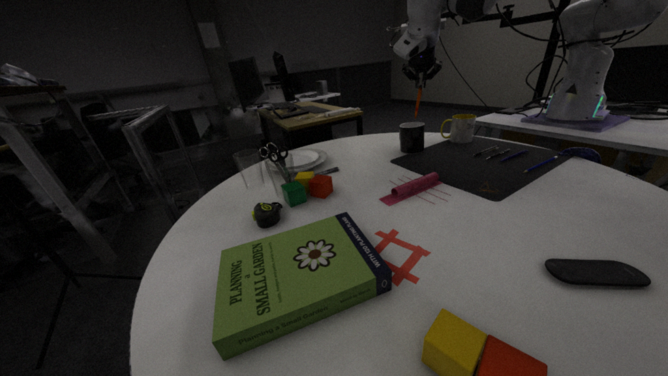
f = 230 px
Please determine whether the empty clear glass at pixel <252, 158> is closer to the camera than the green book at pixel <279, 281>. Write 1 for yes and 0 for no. 0
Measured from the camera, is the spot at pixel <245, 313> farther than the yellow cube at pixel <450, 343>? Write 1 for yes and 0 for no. 1
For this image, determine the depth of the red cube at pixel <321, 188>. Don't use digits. Sixty-three centimetres.
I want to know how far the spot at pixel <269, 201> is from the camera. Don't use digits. Sixty-seven centimetres.
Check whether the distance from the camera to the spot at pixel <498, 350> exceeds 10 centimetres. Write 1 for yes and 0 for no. 1
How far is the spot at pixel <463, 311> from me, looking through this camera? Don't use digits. Thirty-three centimetres.
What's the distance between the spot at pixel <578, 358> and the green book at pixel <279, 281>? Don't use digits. Thirty-eight centimetres.
